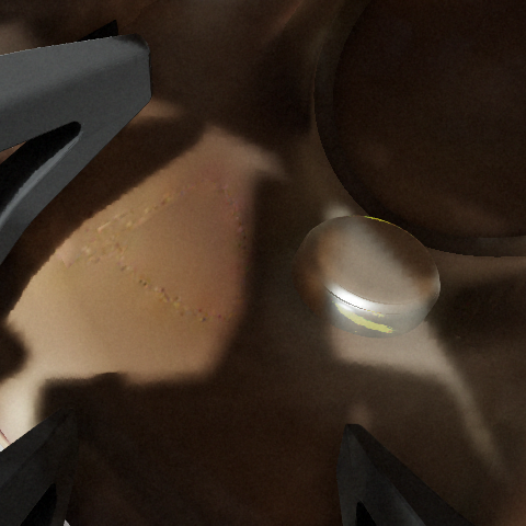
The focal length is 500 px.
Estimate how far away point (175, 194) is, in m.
0.144
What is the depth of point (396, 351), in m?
0.158
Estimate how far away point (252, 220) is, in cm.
16.9
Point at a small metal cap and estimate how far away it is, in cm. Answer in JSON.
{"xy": [346, 256], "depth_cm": 15.6}
